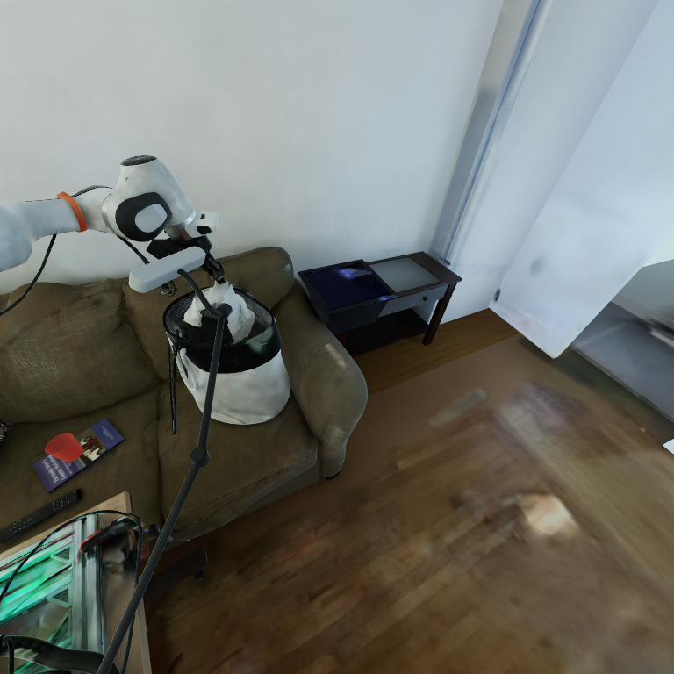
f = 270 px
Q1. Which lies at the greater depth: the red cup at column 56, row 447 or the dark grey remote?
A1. red cup

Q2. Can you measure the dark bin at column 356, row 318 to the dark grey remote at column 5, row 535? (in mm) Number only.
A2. 1331

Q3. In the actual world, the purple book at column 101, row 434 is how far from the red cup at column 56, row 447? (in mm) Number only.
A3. 119

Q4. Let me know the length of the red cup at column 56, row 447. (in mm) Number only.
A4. 103

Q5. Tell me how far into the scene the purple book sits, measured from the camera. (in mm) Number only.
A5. 1039

